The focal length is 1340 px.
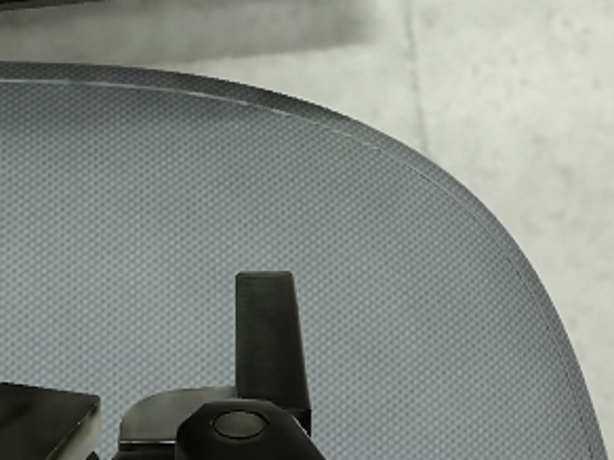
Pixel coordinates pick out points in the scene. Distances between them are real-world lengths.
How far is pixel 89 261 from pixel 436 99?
0.657 metres

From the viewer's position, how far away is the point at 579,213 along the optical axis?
3.537 ft

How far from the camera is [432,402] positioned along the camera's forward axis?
17.91 inches

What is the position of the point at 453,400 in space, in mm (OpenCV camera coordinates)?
(49, 57, 457)

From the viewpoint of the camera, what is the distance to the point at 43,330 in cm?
43.7

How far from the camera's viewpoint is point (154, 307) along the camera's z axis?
44.4 cm

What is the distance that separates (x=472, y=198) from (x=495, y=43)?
0.613m

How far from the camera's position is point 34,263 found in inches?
17.32

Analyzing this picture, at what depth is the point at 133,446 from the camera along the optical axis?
132 mm

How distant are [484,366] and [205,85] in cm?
14.1

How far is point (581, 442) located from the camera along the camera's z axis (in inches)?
18.75

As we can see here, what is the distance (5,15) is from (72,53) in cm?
5.9

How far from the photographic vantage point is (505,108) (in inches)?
42.42

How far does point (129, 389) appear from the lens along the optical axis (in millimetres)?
440

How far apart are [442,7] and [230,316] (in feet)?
2.219

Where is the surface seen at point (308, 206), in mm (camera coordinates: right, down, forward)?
(0, -8, 464)

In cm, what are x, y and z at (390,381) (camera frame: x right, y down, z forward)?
(2.8, 5.1, 45.3)

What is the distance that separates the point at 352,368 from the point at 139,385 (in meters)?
0.071
